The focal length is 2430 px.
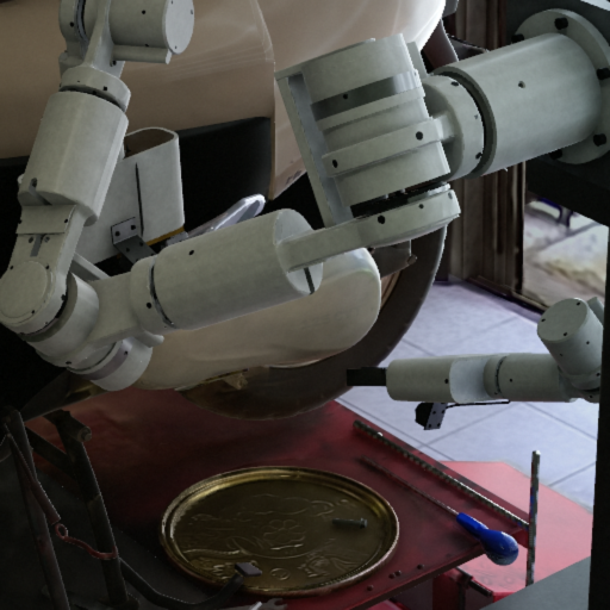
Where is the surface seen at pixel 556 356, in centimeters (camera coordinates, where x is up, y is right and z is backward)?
(-5.3, 25.6, -247.2)

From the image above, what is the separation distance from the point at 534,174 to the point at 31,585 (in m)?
0.818

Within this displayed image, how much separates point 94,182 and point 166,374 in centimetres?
52.8

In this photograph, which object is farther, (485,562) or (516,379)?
(485,562)

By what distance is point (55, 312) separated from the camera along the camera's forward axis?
2.004 m

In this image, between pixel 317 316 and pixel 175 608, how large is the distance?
13.66 inches

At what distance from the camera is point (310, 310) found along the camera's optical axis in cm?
261.6

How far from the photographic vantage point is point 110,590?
8.496 ft

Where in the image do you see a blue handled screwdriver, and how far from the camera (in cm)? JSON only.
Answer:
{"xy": [509, 551], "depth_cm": 266.7}

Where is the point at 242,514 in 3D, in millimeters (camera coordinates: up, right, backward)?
(-237, -71, -2764)

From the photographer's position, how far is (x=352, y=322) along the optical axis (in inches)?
104.77

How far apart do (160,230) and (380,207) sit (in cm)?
39.7

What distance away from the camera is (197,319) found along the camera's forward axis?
198.1 cm

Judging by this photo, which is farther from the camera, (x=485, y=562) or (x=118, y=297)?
(x=485, y=562)

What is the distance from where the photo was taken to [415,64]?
1923 mm

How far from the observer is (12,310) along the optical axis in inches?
79.05

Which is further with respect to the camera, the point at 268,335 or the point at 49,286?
the point at 268,335

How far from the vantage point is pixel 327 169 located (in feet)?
6.203

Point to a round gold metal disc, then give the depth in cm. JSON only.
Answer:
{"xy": [261, 527], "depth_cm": 273.8}
